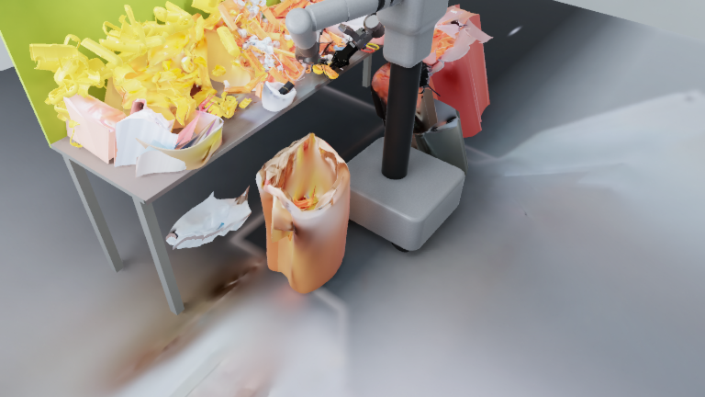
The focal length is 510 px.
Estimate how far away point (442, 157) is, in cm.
274.1
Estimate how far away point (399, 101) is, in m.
2.18
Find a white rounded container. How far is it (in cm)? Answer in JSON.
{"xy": [274, 102], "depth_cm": 202.7}
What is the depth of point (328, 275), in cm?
228.4
